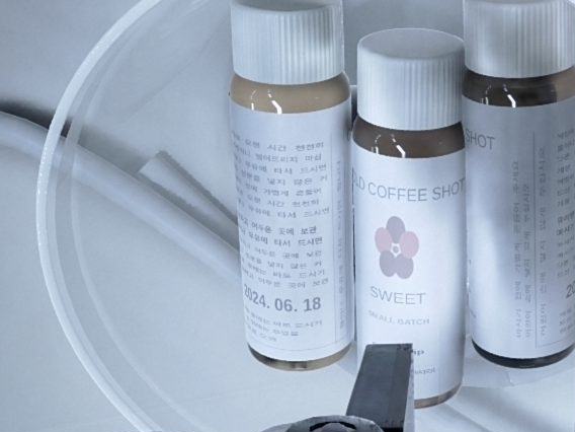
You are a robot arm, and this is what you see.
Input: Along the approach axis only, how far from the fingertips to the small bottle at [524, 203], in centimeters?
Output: 5.4
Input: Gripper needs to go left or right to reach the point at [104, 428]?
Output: left
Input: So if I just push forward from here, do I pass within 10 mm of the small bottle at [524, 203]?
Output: no
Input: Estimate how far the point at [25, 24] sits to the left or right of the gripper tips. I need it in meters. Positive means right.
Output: -0.104
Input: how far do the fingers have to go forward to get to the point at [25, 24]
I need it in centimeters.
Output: 10.6
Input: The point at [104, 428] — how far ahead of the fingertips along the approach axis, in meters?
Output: 0.136
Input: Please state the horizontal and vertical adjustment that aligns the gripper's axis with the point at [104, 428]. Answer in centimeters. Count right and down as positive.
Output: [-10.4, 5.6]
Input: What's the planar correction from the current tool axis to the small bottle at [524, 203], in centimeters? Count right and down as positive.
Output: [0.8, -2.2]
